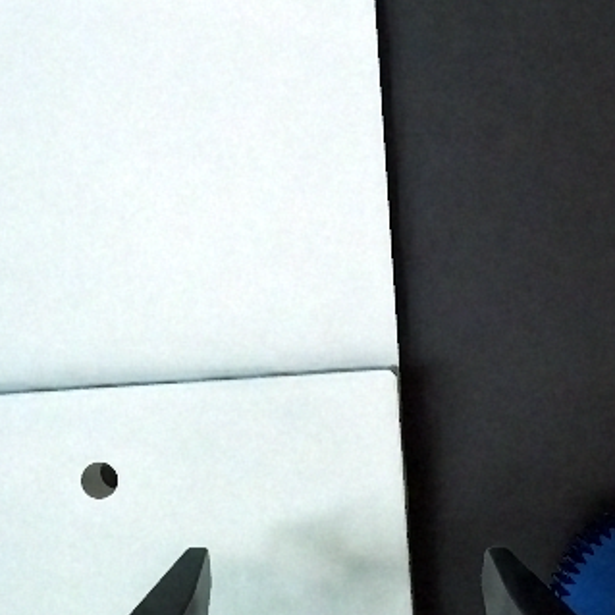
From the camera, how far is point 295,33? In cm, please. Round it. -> 18 cm.
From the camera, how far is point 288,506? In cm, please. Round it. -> 16 cm.
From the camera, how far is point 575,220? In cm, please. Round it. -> 18 cm.
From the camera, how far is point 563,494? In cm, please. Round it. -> 17 cm.
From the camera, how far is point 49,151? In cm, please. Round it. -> 18 cm.
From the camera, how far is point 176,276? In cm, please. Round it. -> 18 cm.
